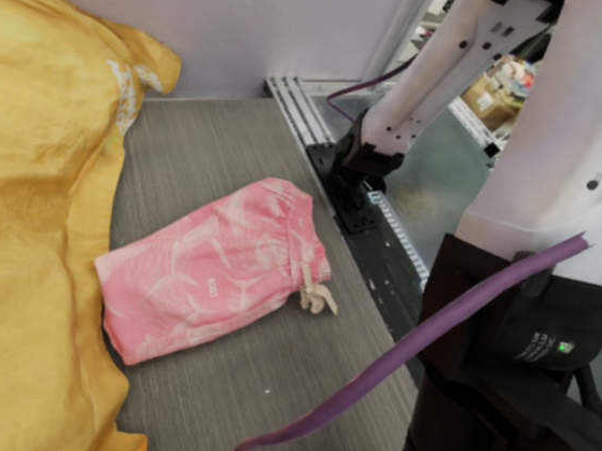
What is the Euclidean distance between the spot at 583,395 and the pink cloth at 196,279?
The distance is about 0.329m.
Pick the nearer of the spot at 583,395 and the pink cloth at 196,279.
It looks like the spot at 583,395 is nearer.
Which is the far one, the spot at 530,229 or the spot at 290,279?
The spot at 290,279, it's more distant.
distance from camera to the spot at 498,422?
Maybe 0.144m.
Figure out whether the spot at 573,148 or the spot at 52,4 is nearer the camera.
The spot at 573,148 is closer.
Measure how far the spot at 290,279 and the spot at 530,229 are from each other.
About 0.259m, straight-line.
